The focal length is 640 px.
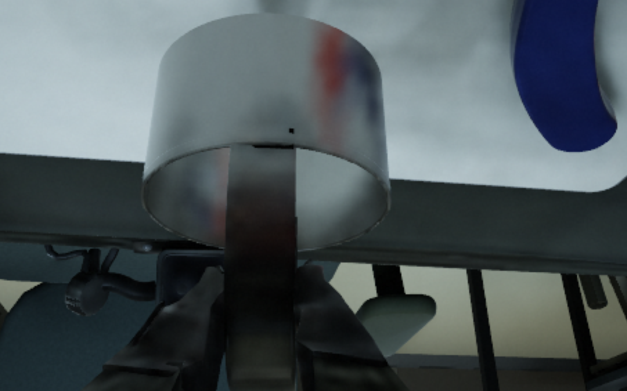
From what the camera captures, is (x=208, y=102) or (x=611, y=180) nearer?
(x=208, y=102)

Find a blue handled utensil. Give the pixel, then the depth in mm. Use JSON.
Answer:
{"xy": [562, 47], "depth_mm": 200}

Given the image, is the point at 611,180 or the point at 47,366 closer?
the point at 611,180

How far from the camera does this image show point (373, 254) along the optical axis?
40.2 cm

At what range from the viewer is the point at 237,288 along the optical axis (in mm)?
113

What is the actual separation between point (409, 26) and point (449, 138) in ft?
0.240

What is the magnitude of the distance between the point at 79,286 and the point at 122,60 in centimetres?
18.6

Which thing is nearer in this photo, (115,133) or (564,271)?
(115,133)

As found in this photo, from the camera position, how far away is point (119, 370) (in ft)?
0.303

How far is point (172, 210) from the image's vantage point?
158 mm

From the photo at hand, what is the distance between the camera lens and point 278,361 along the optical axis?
11.6cm

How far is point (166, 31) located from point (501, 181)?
17.4 centimetres

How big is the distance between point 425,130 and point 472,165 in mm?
39

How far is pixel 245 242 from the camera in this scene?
0.373ft

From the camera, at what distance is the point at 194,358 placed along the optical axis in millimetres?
98

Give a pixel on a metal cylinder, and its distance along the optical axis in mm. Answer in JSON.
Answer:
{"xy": [247, 184], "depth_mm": 117}

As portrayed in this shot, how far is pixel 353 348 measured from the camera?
0.311 feet

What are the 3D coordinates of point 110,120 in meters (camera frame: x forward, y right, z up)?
(0.255, -0.082, 0.030)

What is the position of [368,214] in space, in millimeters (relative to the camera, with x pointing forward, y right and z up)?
(158, 14, -5)
